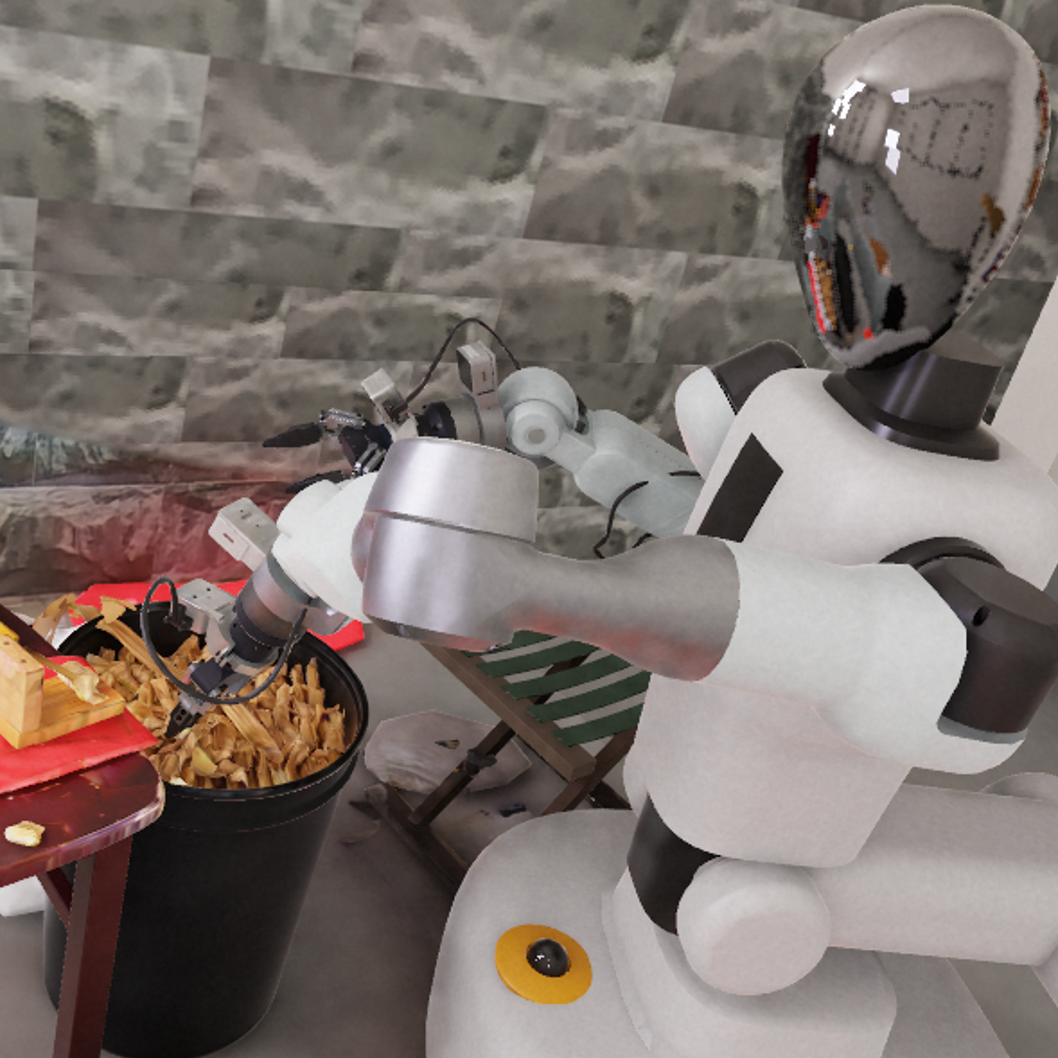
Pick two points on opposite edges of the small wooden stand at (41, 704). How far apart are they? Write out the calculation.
Real size ≈ 7.8 cm
Opposite edges: (21, 748), (60, 664)
Apparent size = sqrt((60 - 21)^2 + (748 - 664)^2) = 93 px
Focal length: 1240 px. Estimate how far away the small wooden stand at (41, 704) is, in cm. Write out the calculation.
Depth = focal length * real size / apparent size = 1240 * 7.8 / 93 = 104.0 cm
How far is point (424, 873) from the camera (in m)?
1.637
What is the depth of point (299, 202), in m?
1.915
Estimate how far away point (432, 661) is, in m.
2.096
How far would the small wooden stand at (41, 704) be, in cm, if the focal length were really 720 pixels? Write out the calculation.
Depth = focal length * real size / apparent size = 720 * 7.8 / 93 = 60.4 cm
